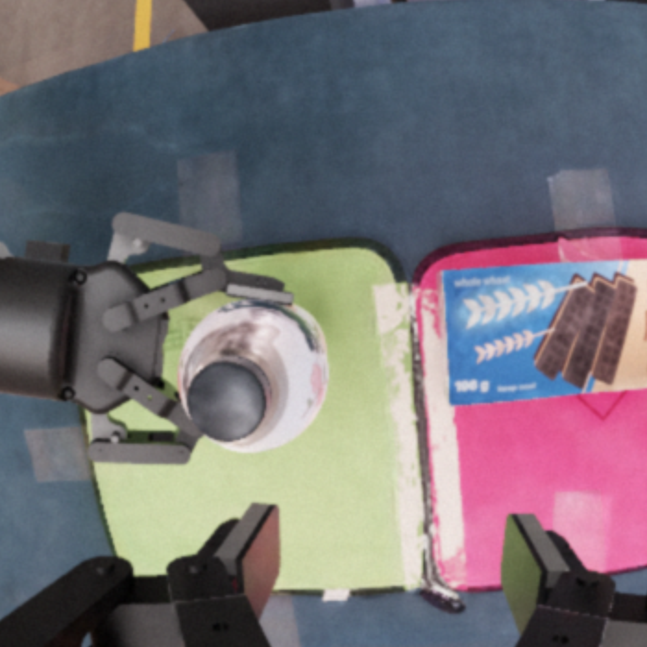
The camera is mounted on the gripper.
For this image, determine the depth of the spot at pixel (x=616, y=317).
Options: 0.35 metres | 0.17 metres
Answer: 0.35 metres
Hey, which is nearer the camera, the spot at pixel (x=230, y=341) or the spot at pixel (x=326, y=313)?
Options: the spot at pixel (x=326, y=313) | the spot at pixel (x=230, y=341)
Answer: the spot at pixel (x=230, y=341)
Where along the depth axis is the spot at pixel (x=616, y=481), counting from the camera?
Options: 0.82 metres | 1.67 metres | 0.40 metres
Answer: 0.40 metres
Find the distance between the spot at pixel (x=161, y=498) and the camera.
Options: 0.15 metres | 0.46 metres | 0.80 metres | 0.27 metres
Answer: 0.46 metres
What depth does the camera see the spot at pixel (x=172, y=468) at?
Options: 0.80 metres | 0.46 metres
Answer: 0.46 metres
